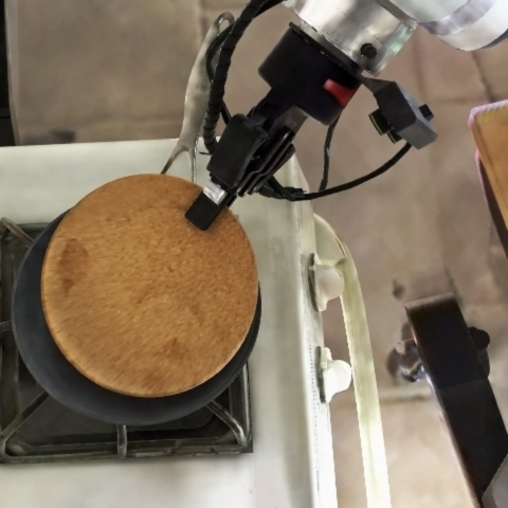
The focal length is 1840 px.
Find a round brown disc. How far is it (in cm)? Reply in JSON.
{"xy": [134, 285], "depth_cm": 150.0}
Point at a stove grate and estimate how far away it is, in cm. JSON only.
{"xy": [0, 446], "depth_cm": 153.0}
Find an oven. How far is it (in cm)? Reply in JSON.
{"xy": [360, 357], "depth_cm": 171.3}
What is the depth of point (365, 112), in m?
2.671
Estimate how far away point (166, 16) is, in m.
2.734
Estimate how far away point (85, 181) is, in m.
1.644
